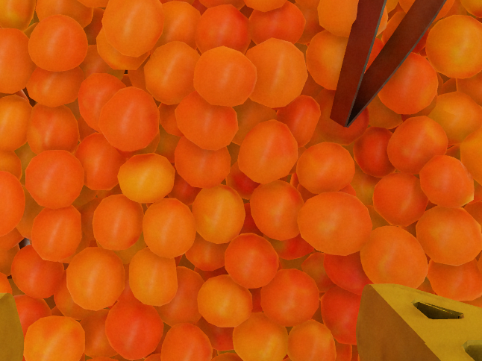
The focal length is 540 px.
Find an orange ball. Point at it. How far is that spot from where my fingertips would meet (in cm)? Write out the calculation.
Where the fingertips would meet: at (188, 312), depth ~ 9.3 cm
Orange ball: at (394, 258), depth ~ 24.6 cm
Ahead = object depth - fingertip depth = 24.6 - 9.3 = 15.3 cm
Right of the fingertips ~ 9.2 cm
Down from the fingertips ~ 2.3 cm
Straight-line distance = sqrt(ahead**2 + right**2 + down**2) = sqrt(15.3**2 + 9.2**2 + 2.3**2) = 18.0 cm
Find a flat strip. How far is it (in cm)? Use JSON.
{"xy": [356, 98], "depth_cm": 25.4}
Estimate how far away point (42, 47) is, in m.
0.246
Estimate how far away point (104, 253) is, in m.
0.277
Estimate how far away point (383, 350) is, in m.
0.083
